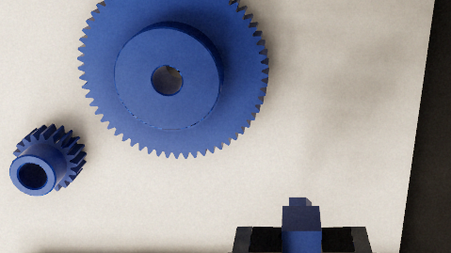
1. Is the small blue gear small enough across to fit a 43 mm opening?
yes
2. Tell me how far into the scene the large blue toothed disc at pixel (133, 30) sits, measured from the camera. Measure in mm. Digits only.
177
3. In the actual world, the large blue toothed disc at pixel (133, 30) is how far from the small blue gear at pixel (56, 158) (mm)? Digits only.
52
